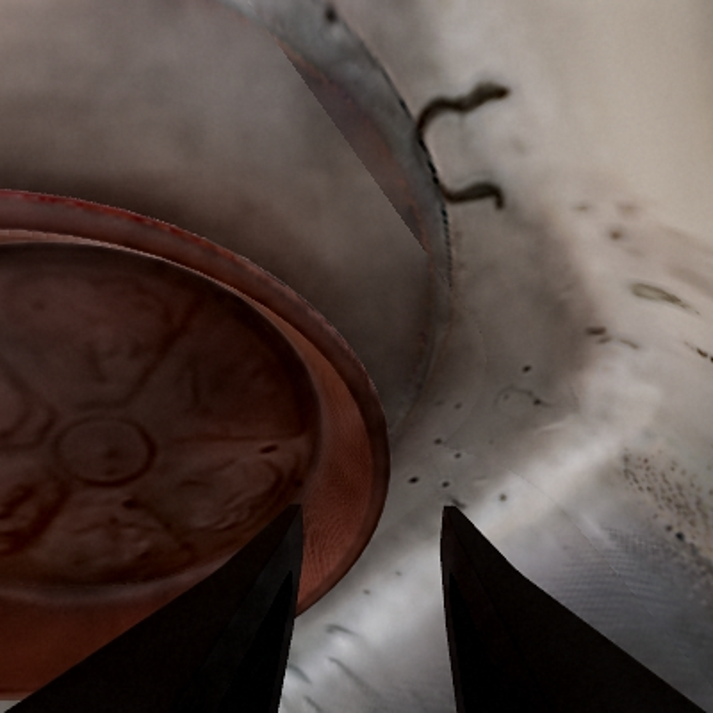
How long is a straight line from the fingertips to the spot at (546,13) (centimetres)?
The spot at (546,13) is located 11.2 centimetres from the end effector's fingertips.

is the spot at (446,159) more right than the gripper fingers
Write 1 for yes and 0 for no.
1

How far would my fingertips travel in a straight line to get to the spot at (387,147) (centimetres)?
Distance from the fingertips to the spot at (387,147): 8.9 centimetres.

In the picture from the camera on the wrist, what's the up/down difference between the spot at (446,159) and the gripper's direction line (centimetres)?
In the tool frame, the up-or-down offset from the tool line to the spot at (446,159) is 8.2 centimetres up.

Report the distance the spot at (446,159) lies ahead of the fingertips along the gripper's heading. Report lengths in centimetres.
The approach depth from the fingertips to the spot at (446,159) is about 3.2 centimetres.

